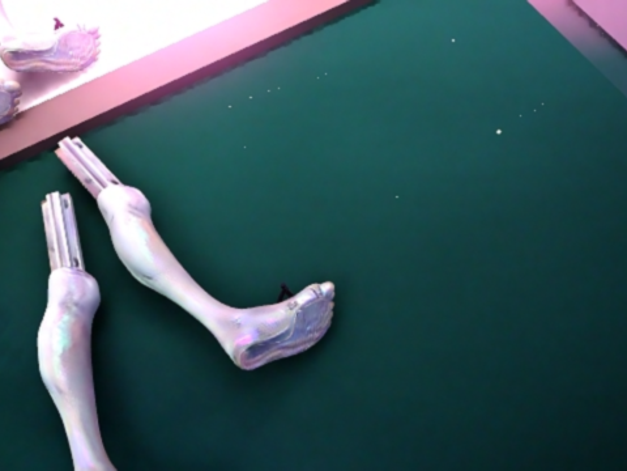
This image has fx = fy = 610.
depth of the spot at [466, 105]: 0.453 m.
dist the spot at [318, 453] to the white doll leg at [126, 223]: 0.187 m.
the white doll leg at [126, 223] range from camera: 0.393 m.
